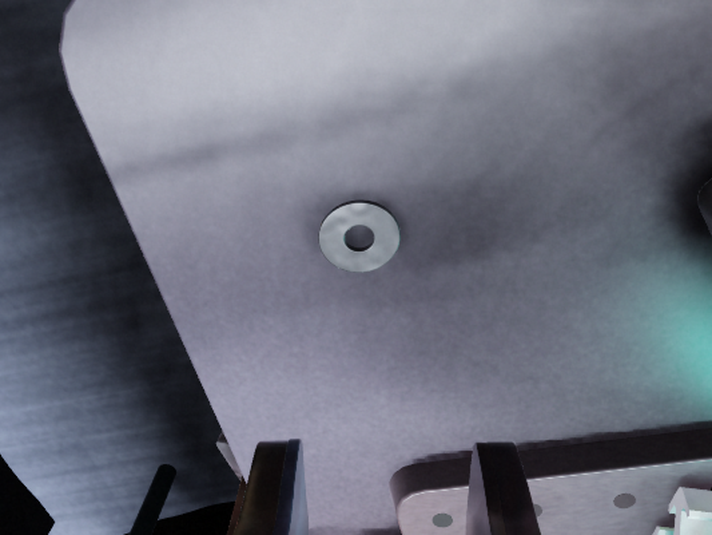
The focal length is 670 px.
the point at (197, 109) depth from viewpoint (centimeters) = 15
depth at the washer at (350, 213) (centimeters) = 16
camera-to-point at (497, 122) distance (centimeters) = 15
Distance (the point at (353, 471), the washer at (350, 213)) (centimeters) = 9
additional distance the point at (353, 471) beyond the point at (406, 169) (centimeters) = 5
the point at (254, 353) distance from viewpoint (centimeters) = 18
measured depth of the point at (601, 475) (centimeters) = 18
